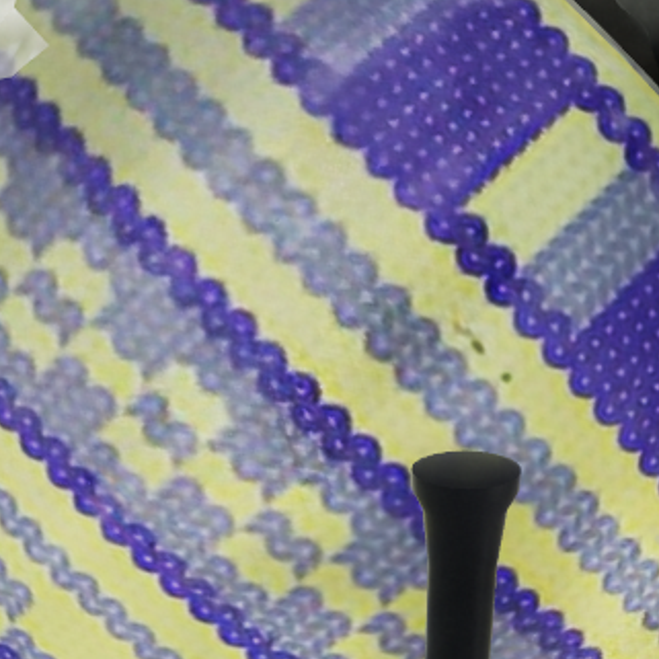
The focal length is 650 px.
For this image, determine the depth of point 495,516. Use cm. Roughly 8cm.
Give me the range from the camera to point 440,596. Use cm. Roughly 9cm.
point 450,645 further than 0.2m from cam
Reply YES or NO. NO.
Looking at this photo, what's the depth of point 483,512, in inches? Roughly 3in.
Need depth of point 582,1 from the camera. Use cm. Roughly 19cm.
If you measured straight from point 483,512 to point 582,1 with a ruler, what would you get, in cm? Roughly 19cm.
